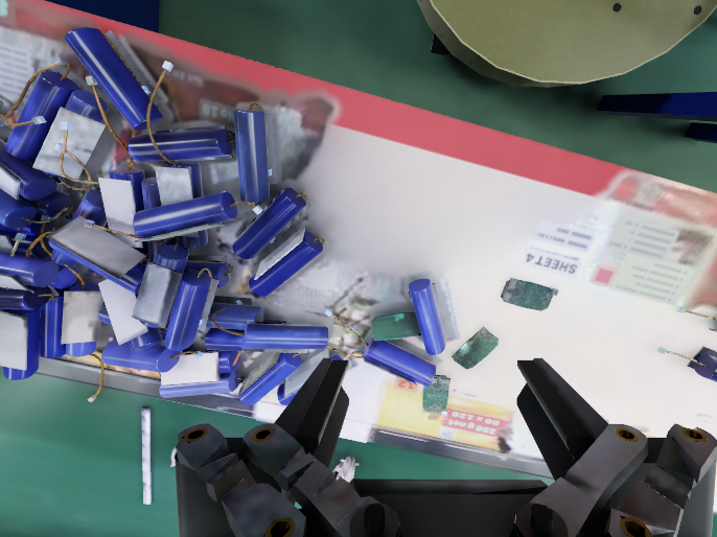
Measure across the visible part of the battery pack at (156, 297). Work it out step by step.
Physical span ≈ 6.6 cm
Edge pixels: (148, 326), (171, 245)
Span in the image = √((171 − 148)² + (326 − 245)²) = 84 px
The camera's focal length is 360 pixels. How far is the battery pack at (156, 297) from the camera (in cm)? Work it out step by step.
Depth = focal length × physical span / span in the image = 360 × 6.6 / 84 = 28.3 cm
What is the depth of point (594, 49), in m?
0.59
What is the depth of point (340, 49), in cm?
91.3
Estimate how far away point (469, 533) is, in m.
0.08
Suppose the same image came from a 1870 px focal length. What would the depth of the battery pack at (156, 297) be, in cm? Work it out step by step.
Depth = focal length × physical span / span in the image = 1870 × 6.6 / 84 = 146.9 cm
